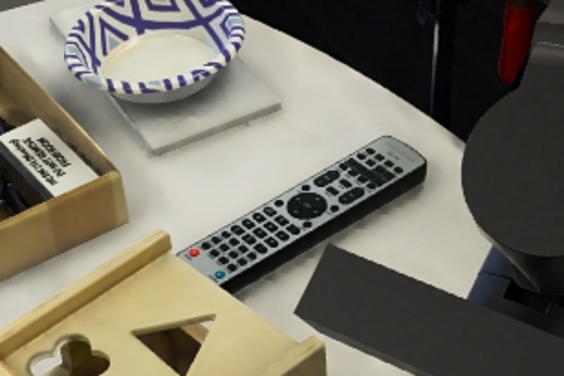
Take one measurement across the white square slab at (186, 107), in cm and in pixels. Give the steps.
Real size ≈ 11.9 cm
Opposite edges: (128, 123), (267, 86)
Size in the image = √((267 - 128)² + (123 - 86)²) = 144 px
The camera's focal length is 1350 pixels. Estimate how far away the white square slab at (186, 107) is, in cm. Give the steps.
Distance from the camera = focal length × real size / size in the image = 1350 × 11.9 / 144 = 111.6 cm
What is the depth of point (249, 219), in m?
0.971
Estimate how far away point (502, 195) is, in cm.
41.4
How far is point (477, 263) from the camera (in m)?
0.948
